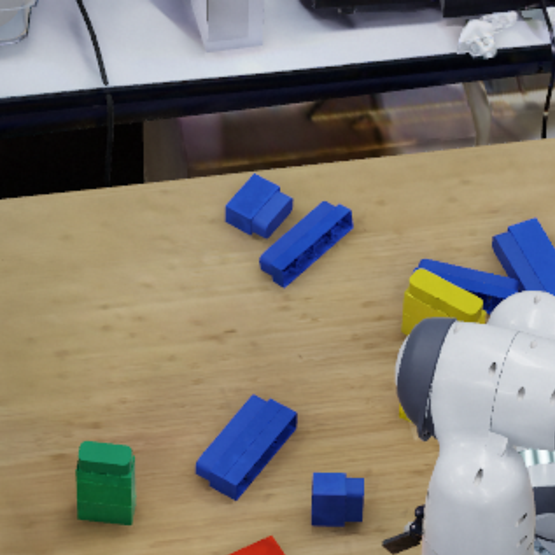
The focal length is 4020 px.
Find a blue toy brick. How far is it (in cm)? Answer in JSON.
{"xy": [337, 498], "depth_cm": 455.1}
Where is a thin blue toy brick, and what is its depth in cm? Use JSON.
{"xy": [330, 226], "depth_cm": 481.7}
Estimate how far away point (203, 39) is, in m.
4.969
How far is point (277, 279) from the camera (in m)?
4.796
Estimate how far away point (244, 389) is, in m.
4.713
